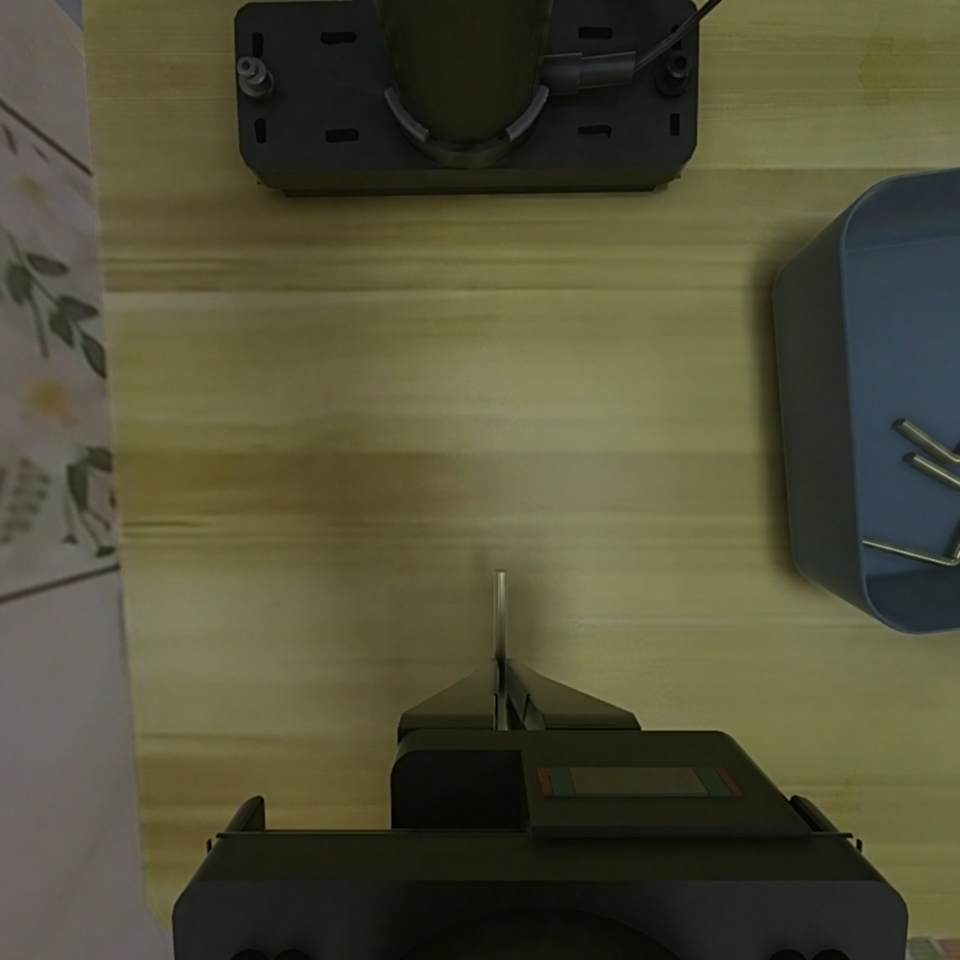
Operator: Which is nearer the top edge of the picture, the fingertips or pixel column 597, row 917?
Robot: The fingertips are nearer the top of the picture than pixel column 597, row 917.
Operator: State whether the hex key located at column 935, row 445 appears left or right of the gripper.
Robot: Right, that's it.
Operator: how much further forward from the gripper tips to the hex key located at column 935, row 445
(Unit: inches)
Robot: 1.3 in ahead.
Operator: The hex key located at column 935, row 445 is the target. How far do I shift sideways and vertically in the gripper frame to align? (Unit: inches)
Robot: You'd move 8.4 in to the right and 3.7 in up.
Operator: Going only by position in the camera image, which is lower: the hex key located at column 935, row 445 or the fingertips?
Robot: In the camera image, the fingertips appear lower than the hex key located at column 935, row 445.
